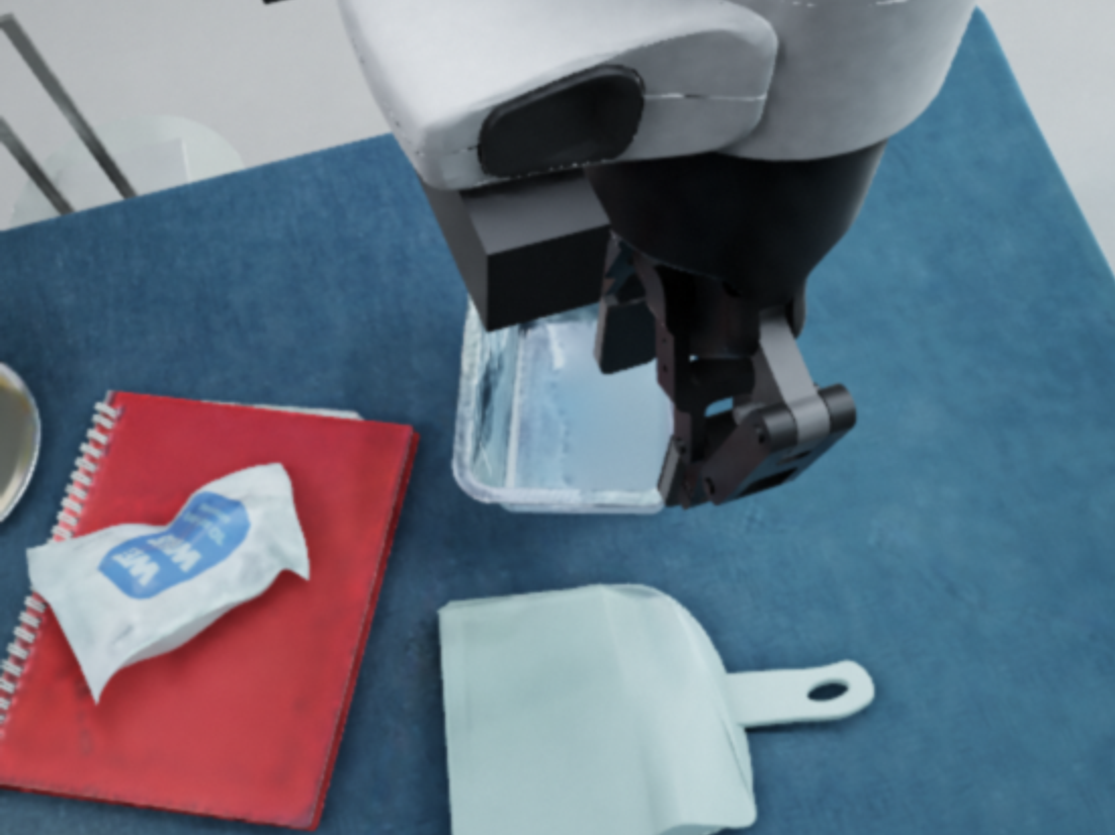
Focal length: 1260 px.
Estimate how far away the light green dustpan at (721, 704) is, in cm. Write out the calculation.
Real span ≈ 20.2 cm
Edge pixels: (447, 737), (874, 687)
Span in pixels = √((874 - 447)² + (737 - 687)²) = 430 px
Depth = focal length × real span / span in pixels = 1260 × 20.2 / 430 = 59.2 cm
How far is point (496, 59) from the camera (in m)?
0.223
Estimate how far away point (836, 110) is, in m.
0.244
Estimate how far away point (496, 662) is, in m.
0.608
